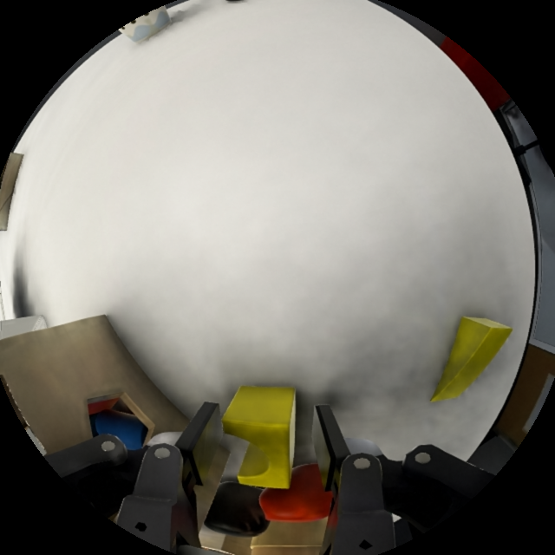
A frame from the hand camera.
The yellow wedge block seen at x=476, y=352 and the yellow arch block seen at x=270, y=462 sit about 0.119 metres from each other.
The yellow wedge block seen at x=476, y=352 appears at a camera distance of 0.066 metres.
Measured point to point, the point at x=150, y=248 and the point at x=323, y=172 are 0.101 metres apart.
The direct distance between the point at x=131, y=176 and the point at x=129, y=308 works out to 0.085 metres.
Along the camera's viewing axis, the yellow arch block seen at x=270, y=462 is 0.069 metres out.
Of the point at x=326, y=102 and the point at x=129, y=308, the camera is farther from the point at x=129, y=308.
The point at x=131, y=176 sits 0.097 metres from the camera.
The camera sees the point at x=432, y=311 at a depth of 0.087 metres.
